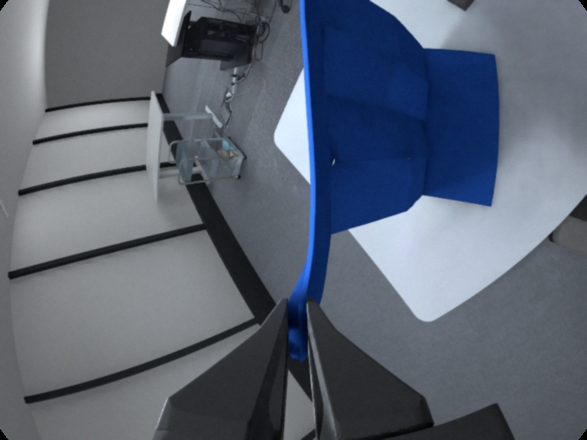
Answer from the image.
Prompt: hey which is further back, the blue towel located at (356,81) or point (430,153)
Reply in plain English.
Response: Of the pair the blue towel located at (356,81) and point (430,153), the one farther out is point (430,153).

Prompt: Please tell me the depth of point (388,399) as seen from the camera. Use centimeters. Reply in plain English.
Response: The depth of point (388,399) is 3.7 cm.

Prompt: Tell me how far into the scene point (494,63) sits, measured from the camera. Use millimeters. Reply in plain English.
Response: The camera is separated from point (494,63) by 291 mm.

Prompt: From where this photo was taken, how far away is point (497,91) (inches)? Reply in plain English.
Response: Point (497,91) lies at roughly 12.1 in from the camera.

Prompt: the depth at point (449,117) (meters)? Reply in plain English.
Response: Point (449,117) is at a depth of 0.376 m.

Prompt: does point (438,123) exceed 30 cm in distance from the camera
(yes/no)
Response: yes

